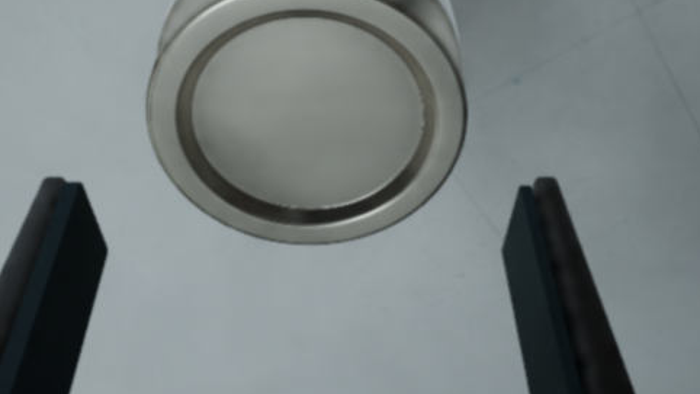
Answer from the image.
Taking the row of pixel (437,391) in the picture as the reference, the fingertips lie above it.
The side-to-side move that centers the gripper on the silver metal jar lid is 10 mm right.
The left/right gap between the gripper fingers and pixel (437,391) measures 61 mm right.
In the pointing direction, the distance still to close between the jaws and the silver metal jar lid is 33 mm.
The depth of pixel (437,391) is 384 mm.
